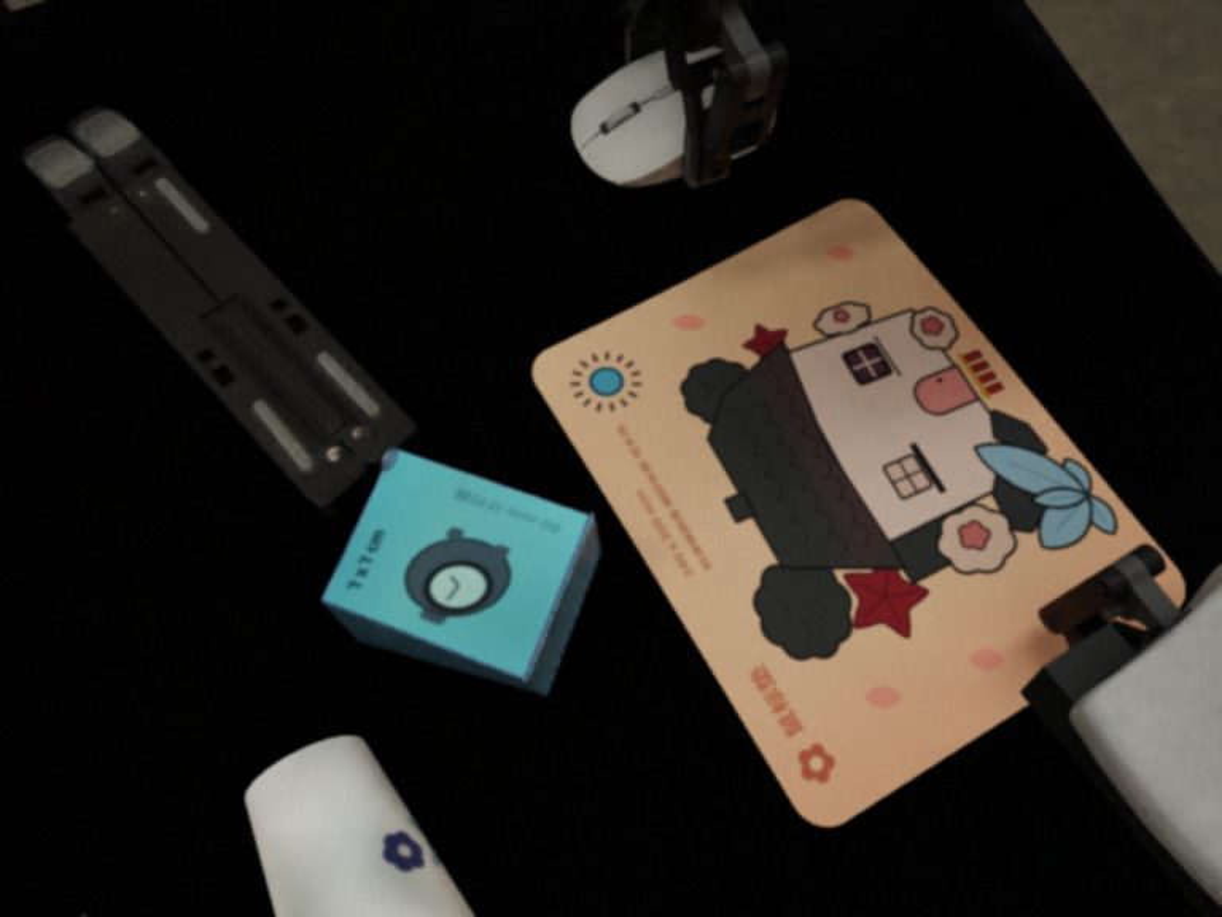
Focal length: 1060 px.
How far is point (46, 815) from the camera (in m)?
0.445
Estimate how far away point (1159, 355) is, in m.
0.529
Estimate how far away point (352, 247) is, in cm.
56.3
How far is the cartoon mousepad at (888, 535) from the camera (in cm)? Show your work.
Real span ≈ 25.9 cm
Endpoints: (716, 264), (1005, 719)
Span in the image = √((1005 - 716)² + (719 - 264)²) = 539 px
Distance from the camera = focal length · real span / span in the image = 1060 · 25.9 / 539 = 50.9 cm
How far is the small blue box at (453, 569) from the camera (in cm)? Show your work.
Real span ≈ 10.3 cm
Endpoints: (351, 536), (579, 611)
Span in the image = √((579 - 351)² + (611 - 536)²) = 240 px
Distance from the camera = focal length · real span / span in the image = 1060 · 10.3 / 240 = 45.5 cm
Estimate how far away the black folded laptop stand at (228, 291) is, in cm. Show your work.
Real span ≈ 6.2 cm
Endpoints: (170, 343), (262, 262)
Span in the image = √((262 - 170)² + (343 - 262)²) = 123 px
Distance from the camera = focal length · real span / span in the image = 1060 · 6.2 / 123 = 53.4 cm
